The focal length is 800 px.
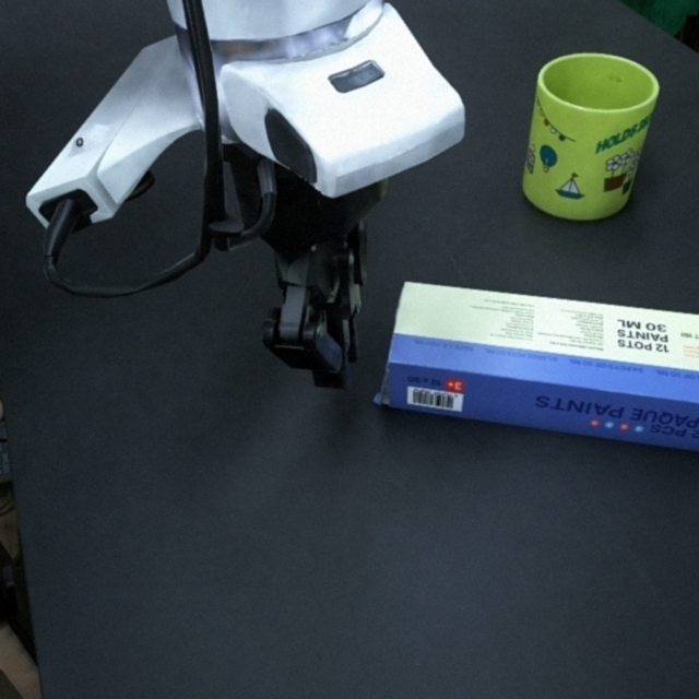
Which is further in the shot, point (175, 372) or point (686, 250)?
point (686, 250)

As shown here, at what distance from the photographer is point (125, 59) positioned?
2.702 feet

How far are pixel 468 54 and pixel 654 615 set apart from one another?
1.955 feet

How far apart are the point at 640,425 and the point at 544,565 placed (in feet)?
0.341

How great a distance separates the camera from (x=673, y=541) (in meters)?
0.435

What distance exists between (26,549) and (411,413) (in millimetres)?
234

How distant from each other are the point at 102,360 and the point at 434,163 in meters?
0.325

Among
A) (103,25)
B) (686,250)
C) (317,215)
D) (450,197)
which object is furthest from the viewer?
(103,25)

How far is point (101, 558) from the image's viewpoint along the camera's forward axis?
0.436 meters

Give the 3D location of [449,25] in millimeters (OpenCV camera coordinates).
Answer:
(107, -346, 858)

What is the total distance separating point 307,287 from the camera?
387mm

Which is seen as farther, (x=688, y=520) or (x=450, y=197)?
(x=450, y=197)

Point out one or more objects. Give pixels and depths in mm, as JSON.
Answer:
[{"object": "lime-green mug", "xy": [589, 123], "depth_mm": 562}]

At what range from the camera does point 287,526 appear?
0.446m

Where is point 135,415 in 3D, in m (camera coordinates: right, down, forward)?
(-0.134, 0.041, 0.503)

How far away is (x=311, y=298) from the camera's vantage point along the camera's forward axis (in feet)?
1.327

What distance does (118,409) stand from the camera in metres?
0.507

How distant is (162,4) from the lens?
35.84 inches
